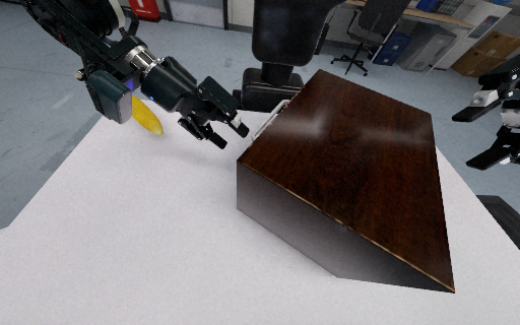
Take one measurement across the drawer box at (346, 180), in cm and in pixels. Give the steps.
Physical size ~ 26.0 cm
Edges: (251, 142), (445, 220)
Size in pixels = sqrt((445 - 251)**2 + (220 - 142)**2) = 209 px
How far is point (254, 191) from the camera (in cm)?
23.3
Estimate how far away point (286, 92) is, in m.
0.601
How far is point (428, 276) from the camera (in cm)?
15.0
